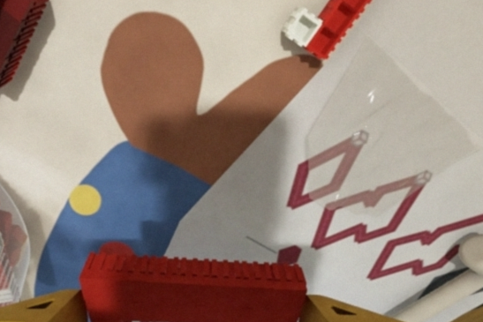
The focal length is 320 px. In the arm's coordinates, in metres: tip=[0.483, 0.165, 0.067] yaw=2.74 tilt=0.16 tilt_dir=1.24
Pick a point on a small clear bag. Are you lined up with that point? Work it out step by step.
Small clear bag: pixel (388, 142)
Where the gripper would land: (197, 186)
Offset right in the image ≈ 0.076 m
Offset up in the image ≈ 0.027 m
Image right, in the arm's axes = (cos(yaw), sin(yaw)) = (cos(2.74), sin(2.74)) = (-0.920, 0.391)
Image up, in the arm's axes = (-sin(yaw), cos(yaw)) = (-0.391, -0.920)
Move = offset right × image right + offset up × image up = 0.076 × (-0.920, 0.391) + 0.027 × (-0.391, -0.920) = (-0.080, 0.005) m
Target = tip + move = (0.483, 0.165) + (-0.080, 0.005) = (0.403, 0.170) m
Length of the move = √((-0.080)² + 0.005²) = 0.080 m
Lined up (within 0.02 m)? 0.080 ≥ 0.02, so no
